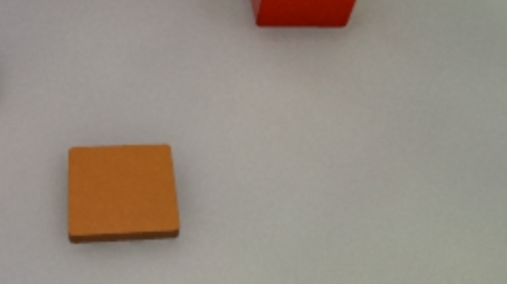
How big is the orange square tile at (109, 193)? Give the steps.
Physical size ≈ 2.4 cm
Edge pixels: (68, 195), (174, 190)
Size in pixels = √((174 − 68)² + (195 − 190)²) = 106 px
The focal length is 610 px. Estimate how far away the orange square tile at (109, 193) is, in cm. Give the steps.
Distance from the camera = focal length × physical size / size in pixels = 610 × 2.4 / 106 = 13.8 cm
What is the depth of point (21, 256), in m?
0.14
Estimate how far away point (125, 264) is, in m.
0.14
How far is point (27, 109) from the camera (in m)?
0.16
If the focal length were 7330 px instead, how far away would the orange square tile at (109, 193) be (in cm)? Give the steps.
Distance from the camera = focal length × physical size / size in pixels = 7330 × 2.4 / 106 = 166.0 cm
